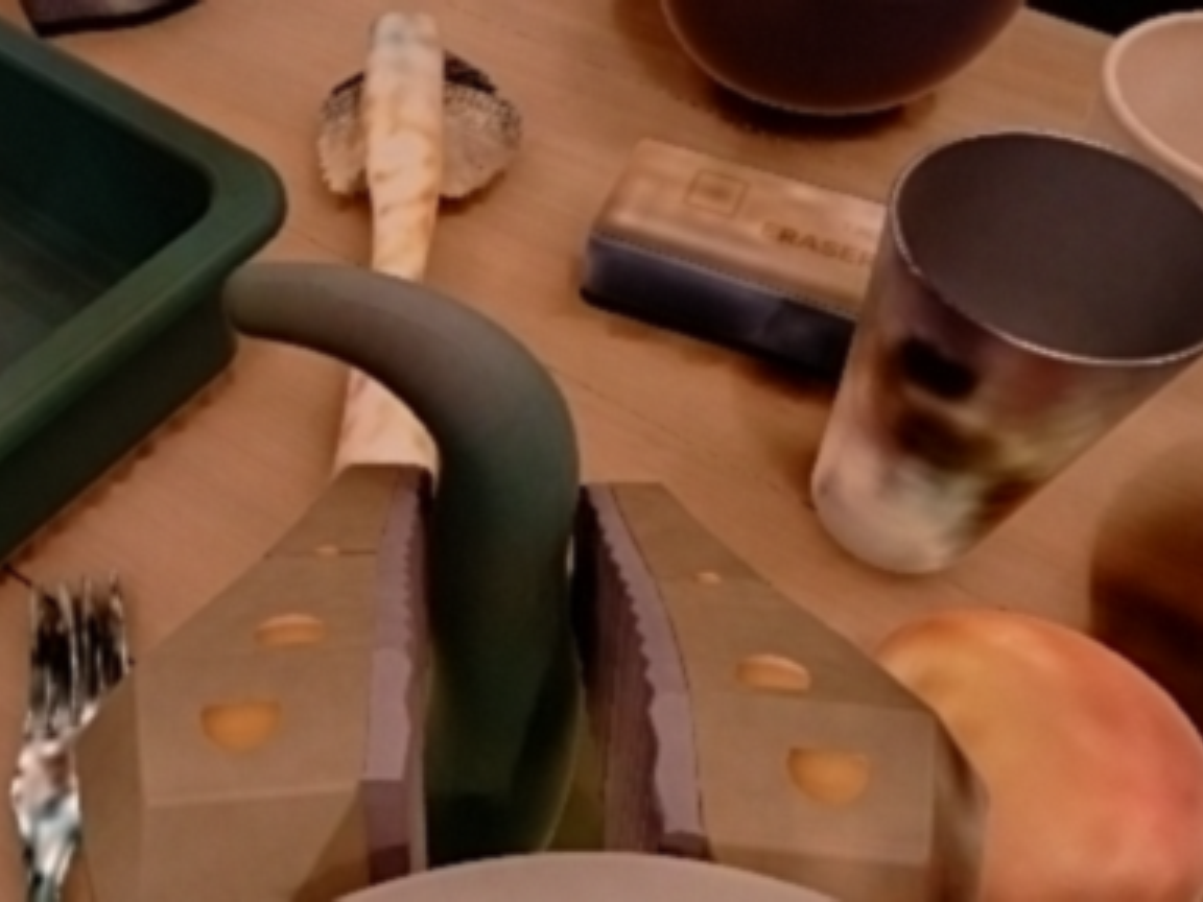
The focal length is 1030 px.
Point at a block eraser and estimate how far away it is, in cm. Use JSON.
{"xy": [734, 223], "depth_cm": 32.5}
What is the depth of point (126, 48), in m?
0.430
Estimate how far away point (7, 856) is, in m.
0.245
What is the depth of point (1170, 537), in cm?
29.6
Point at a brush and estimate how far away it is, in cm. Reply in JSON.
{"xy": [402, 148], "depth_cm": 35.2}
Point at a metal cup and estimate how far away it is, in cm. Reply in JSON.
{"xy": [1082, 264], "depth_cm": 24.9}
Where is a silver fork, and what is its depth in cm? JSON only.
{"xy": [57, 840], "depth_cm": 23.9}
